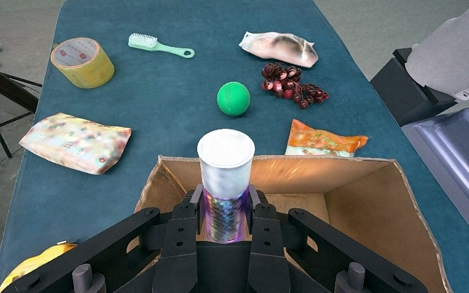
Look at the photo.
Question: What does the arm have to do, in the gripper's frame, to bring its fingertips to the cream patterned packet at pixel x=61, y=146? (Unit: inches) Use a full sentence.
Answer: For the jaws to reach the cream patterned packet at pixel x=61, y=146, they need to travel 10.5 inches left, 0.7 inches up and 6.5 inches forward.

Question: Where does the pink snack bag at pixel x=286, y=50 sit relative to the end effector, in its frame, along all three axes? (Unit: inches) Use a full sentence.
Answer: The TCP reaches the pink snack bag after a tool-frame translation of 5.4 inches right, 8.4 inches up and 12.0 inches forward.

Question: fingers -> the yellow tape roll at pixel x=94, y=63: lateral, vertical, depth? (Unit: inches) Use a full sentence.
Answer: Your fingertips get to the yellow tape roll if you move the hand 10.2 inches left, 6.6 inches up and 10.0 inches forward.

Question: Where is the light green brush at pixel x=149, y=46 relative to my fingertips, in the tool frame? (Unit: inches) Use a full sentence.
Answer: In the end effector's frame, the offset from the fingertips to the light green brush at pixel x=149, y=46 is 7.2 inches left, 9.1 inches up and 13.3 inches forward.

